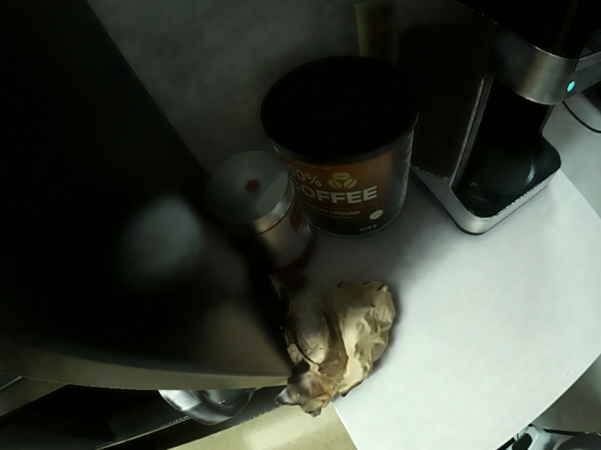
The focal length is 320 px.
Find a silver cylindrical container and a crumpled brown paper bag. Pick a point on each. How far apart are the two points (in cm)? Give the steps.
Silver cylindrical container: pixel (281, 242), depth ≈ 32.6 cm
Crumpled brown paper bag: pixel (354, 312), depth ≈ 30.9 cm
Difference in the image plane ≈ 10.2 cm
Depth difference = 32.6 - 30.9 = 1.7 cm
Distance = √(difference in the image plane² + depth difference²) = √(10.2² + 1.7²) = 10.3 cm
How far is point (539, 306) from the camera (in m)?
0.321
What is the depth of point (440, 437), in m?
0.282
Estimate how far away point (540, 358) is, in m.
0.294
